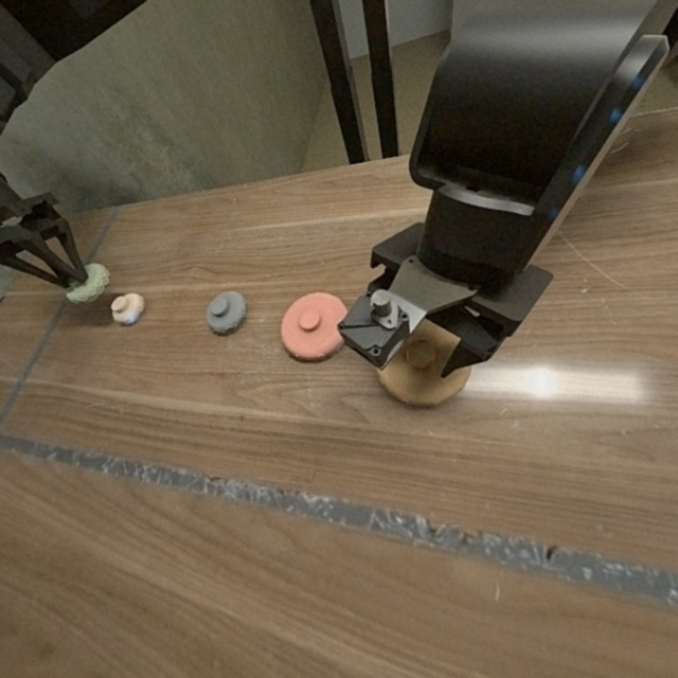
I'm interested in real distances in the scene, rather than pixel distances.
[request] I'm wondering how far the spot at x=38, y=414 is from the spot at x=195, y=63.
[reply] 1.336 m
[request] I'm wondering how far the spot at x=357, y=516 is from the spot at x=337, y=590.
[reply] 0.057 m
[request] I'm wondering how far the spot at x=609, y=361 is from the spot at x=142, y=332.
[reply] 0.568 m
